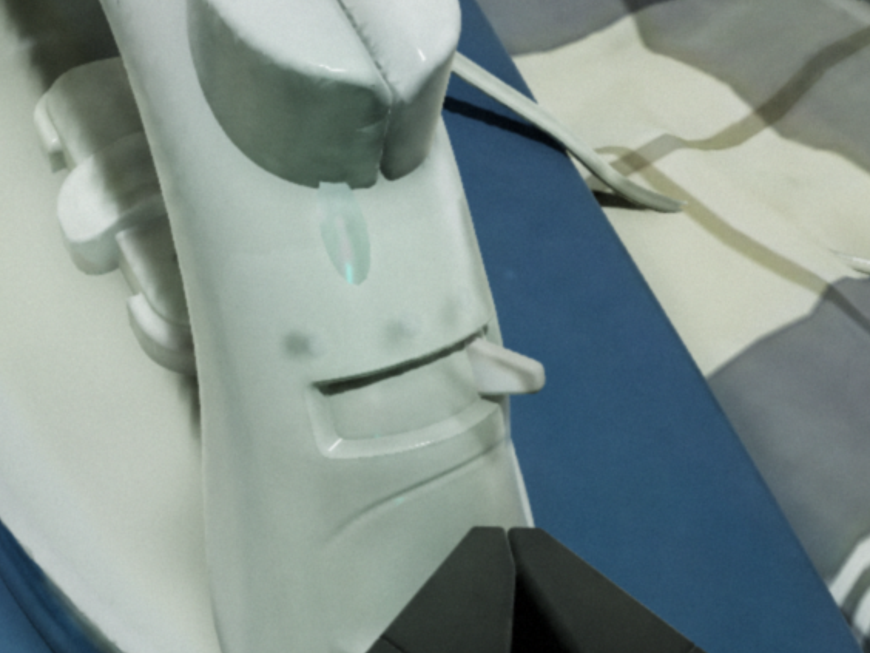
**Question:** Closer to the jaws, the iron cable at (605, 176) or is it the spot at pixel (779, 36)?
**Answer:** iron cable at (605, 176)

**Question:** which way to nudge the arm for the spot at pixel (600, 436), left or right
**Answer:** right

**Question:** Along the gripper's pointing direction, would the spot at pixel (600, 436) lie beyond a 5 centimetres advance?
**Answer:** Yes

